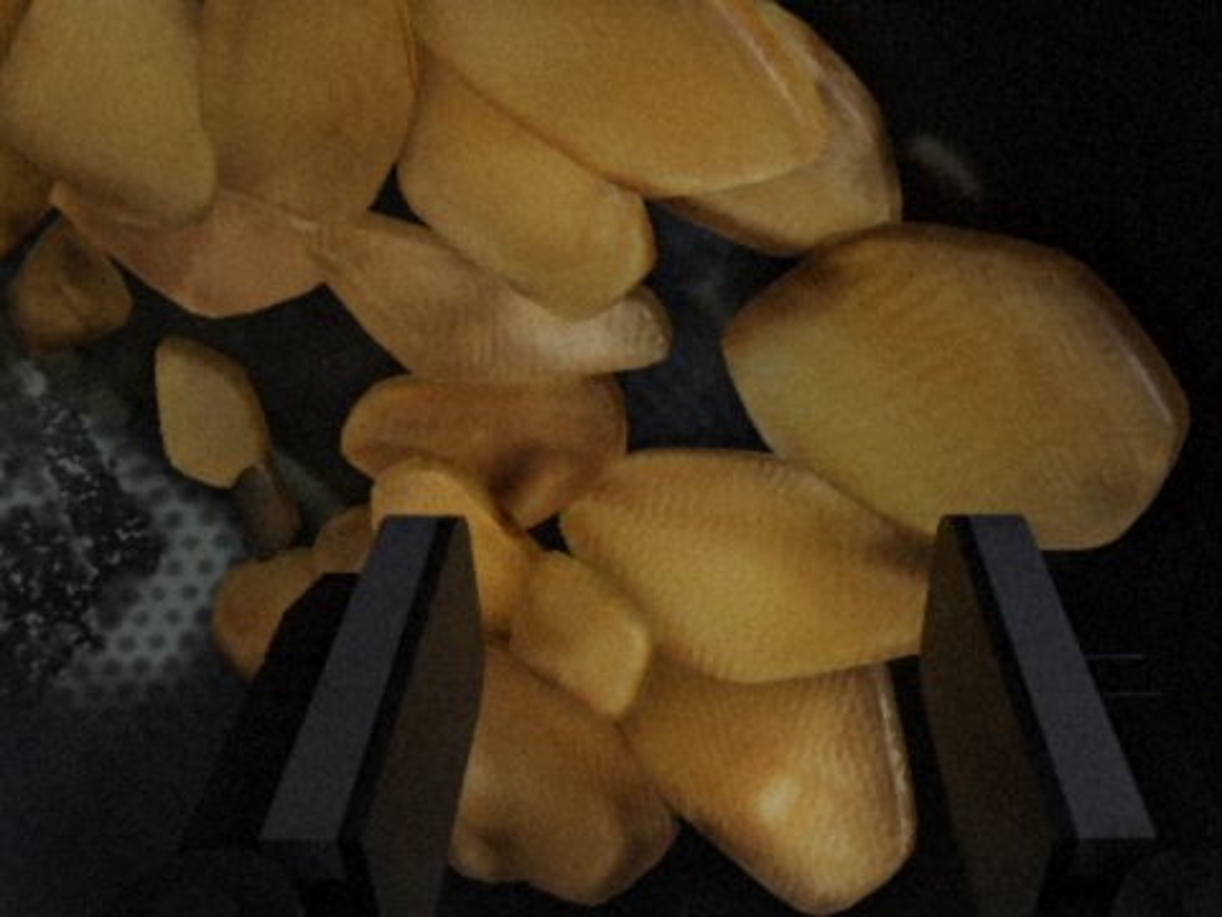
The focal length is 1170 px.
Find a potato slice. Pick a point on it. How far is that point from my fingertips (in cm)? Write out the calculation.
Where the fingertips would meet: pixel (703, 623), depth ≈ 10.8 cm
Potato slice: pixel (204, 421), depth ≈ 24.0 cm
Ahead = object depth − fingertip depth = 24.0 − 10.8 = 13.2 cm
Right of the fingertips ≈ -10.1 cm
Down from the fingertips ≈ -2.3 cm
Distance = √(ahead² + right² + down²) = √(13.2² + (-10.1)² + (-2.3)²) = 16.8 cm
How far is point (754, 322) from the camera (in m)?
0.192
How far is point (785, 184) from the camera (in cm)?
16.8
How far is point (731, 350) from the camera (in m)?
0.202
